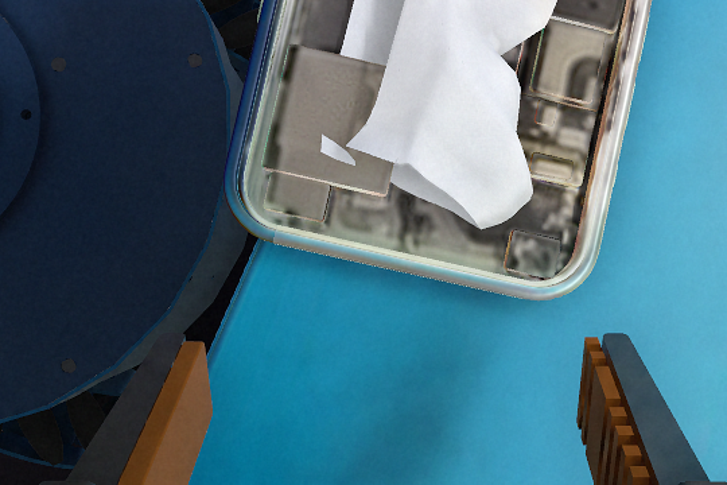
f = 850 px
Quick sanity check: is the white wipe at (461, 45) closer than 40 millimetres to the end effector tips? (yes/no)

No

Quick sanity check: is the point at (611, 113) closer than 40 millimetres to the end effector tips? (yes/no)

No

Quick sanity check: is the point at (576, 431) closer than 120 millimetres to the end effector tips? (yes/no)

Yes

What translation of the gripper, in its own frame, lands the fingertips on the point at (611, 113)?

42 millimetres to the right, 29 millimetres up, 47 millimetres forward

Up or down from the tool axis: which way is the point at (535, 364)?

Down

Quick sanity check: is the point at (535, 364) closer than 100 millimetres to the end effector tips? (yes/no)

Yes

